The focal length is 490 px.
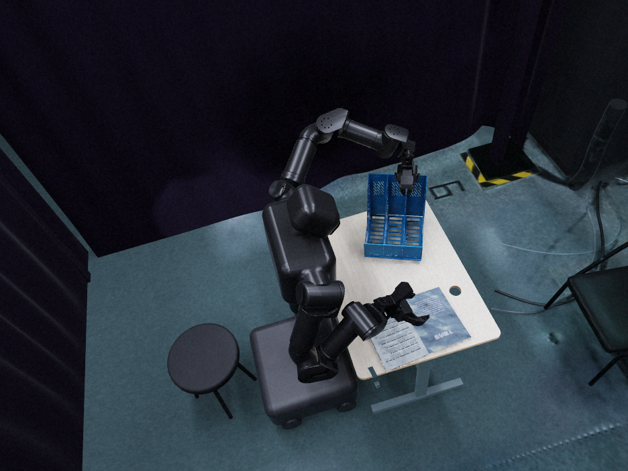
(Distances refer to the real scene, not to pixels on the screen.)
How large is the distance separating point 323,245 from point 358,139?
52.5 cm

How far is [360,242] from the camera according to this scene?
232.6 centimetres

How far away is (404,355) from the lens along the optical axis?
196.0 centimetres

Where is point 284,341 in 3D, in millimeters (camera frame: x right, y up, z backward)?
(-146, -530, -2467)

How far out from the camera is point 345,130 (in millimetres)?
1901

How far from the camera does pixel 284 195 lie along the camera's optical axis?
5.896ft

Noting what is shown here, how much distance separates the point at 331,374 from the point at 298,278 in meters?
0.365

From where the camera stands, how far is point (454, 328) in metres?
2.000

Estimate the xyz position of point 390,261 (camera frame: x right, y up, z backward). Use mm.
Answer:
(349, -117, -2242)

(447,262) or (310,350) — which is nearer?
(310,350)

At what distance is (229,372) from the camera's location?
221.6cm

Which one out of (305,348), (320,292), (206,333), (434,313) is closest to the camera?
(320,292)

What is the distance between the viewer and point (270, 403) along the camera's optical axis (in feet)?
7.503

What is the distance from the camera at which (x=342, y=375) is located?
91.52 inches

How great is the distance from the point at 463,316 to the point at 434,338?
162 mm

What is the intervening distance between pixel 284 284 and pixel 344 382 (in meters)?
0.891

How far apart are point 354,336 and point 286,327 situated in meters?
0.915

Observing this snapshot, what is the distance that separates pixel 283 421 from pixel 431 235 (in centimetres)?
112.6

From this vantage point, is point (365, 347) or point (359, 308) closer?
point (359, 308)

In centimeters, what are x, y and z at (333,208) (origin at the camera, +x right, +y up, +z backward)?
(6.1, 8.5, -157.9)

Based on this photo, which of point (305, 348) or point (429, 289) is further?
point (429, 289)

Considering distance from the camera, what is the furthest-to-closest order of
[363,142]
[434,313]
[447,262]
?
1. [447,262]
2. [434,313]
3. [363,142]

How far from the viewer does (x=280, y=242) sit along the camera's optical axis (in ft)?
5.359
